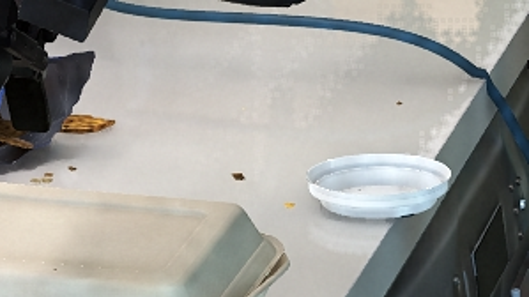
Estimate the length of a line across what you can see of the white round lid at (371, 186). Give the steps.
Real size ≈ 8.7 cm
Edges: (309, 186), (447, 186)
Size in pixels = 447 - 309 = 138 px
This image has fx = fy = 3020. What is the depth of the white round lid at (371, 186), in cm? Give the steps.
Depth = focal length * real size / size in pixels = 3020 * 8.7 / 138 = 190.4 cm
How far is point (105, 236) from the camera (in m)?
1.668
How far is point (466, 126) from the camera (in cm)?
214.7
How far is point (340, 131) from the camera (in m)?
2.104
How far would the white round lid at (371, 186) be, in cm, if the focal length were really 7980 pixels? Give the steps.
Depth = focal length * real size / size in pixels = 7980 * 8.7 / 138 = 503.1 cm
